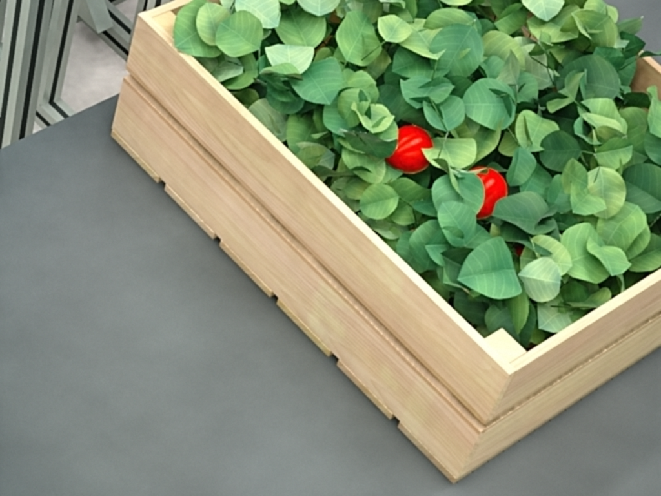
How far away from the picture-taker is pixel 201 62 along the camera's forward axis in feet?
5.175

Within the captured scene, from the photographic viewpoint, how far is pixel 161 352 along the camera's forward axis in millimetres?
1516

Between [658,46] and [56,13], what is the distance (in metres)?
0.693

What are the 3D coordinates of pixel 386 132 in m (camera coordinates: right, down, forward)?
(0.044, -0.091, 1.519)

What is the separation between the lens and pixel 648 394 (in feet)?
5.299

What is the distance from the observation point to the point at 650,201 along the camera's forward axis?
1.556m

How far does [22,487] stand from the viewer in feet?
4.594

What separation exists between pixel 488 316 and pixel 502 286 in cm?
5.6

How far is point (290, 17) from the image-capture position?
1622 mm

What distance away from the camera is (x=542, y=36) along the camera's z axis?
162.8cm

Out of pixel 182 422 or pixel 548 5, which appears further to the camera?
pixel 548 5

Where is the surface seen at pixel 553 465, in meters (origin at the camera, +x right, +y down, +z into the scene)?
(0.177, 0.173, 1.538)

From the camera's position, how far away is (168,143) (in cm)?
160.3

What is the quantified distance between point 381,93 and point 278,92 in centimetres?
11.6

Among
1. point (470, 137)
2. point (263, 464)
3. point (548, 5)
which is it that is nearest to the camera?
point (263, 464)

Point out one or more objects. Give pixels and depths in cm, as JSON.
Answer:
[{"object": "wooden basket", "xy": [405, 380], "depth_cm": 149.3}]

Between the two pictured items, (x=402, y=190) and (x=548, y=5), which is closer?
(x=402, y=190)

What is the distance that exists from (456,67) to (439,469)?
1.091 feet
